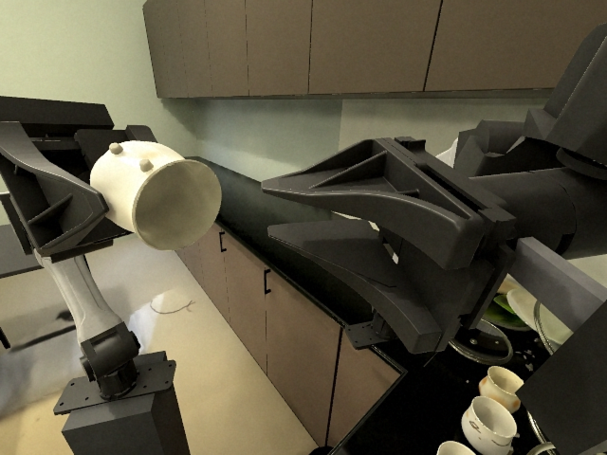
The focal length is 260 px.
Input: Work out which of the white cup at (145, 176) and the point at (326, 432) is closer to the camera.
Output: white cup at (145, 176)
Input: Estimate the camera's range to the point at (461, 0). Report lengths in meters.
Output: 0.558
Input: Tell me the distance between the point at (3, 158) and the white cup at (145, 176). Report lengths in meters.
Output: 0.130
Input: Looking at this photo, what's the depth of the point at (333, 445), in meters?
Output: 1.027
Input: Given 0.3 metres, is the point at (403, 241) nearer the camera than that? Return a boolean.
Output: True
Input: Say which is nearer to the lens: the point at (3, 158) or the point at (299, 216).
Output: point at (3, 158)
